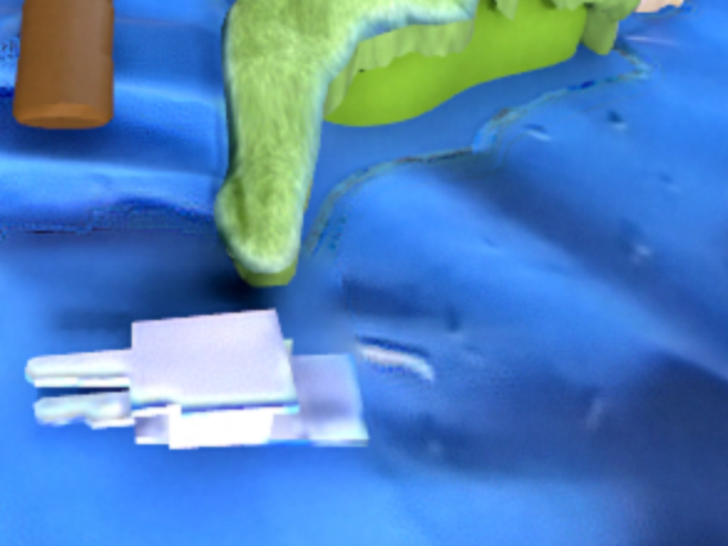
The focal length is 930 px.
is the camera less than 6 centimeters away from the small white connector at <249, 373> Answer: nope
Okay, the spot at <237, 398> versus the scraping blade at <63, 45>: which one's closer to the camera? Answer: spot at <237, 398>
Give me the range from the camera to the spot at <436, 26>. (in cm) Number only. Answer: 17.8
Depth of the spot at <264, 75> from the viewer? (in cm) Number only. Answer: 16.6
